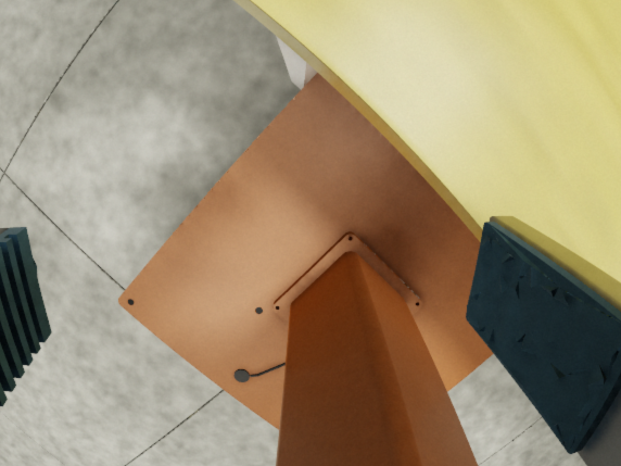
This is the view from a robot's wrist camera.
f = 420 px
Taken left-right from the claw, pixel (387,342) is located 128 mm right.
The axial distance from the jaws to pixel (403,393) is 163 mm.
To reach pixel (400,413), the hand has to go right.
The remaining forward travel before the fingers are even with pixel (387,342) is 239 mm.
In this camera frame, the fingers aim at pixel (387,342) once they move down.
